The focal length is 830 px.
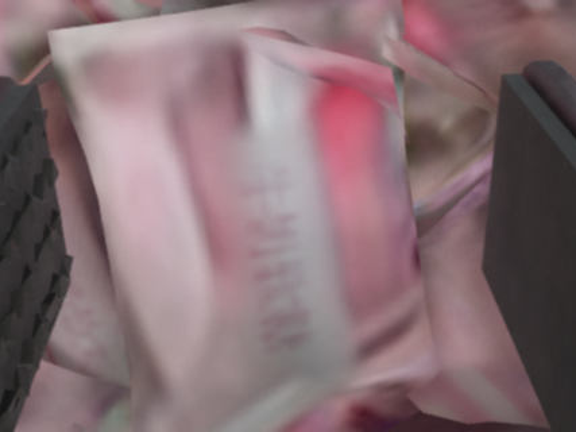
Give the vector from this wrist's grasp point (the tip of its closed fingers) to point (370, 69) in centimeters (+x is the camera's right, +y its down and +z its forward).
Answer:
(1.1, -1.3, 0.5)

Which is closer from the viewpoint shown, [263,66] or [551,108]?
[551,108]

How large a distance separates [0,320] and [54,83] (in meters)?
0.051

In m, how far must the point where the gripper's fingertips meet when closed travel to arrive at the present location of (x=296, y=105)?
0.015

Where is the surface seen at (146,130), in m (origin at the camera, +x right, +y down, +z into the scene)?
(-0.017, -0.010, 0.100)

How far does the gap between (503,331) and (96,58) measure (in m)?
0.066

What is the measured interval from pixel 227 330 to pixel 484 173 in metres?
0.058

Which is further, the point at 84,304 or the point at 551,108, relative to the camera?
the point at 84,304

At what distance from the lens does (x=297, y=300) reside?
10.5cm

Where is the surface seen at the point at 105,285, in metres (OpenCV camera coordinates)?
(-0.025, 0.010, 0.115)

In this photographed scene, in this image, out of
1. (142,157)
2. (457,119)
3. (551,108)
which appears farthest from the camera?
(457,119)

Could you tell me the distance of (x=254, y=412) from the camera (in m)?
0.107

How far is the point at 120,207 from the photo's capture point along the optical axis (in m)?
0.101

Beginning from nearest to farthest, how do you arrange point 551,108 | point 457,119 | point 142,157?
point 551,108 → point 142,157 → point 457,119

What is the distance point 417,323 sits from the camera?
0.113 m

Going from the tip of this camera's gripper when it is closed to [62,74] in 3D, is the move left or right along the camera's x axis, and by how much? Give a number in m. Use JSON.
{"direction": "left", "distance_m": 0.025}

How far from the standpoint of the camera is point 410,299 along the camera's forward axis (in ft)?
0.367

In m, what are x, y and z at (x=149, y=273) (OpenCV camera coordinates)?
(-0.017, 0.007, 0.102)

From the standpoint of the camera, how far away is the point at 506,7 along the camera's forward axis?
11.5cm

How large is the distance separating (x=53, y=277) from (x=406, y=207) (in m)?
0.047

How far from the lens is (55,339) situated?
0.121 meters

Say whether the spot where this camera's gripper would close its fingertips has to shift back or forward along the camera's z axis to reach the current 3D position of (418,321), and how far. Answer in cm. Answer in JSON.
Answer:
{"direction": "forward", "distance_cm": 2.0}

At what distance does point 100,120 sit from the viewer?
0.329 ft

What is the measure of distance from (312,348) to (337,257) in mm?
12

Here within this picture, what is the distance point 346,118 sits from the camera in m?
0.105
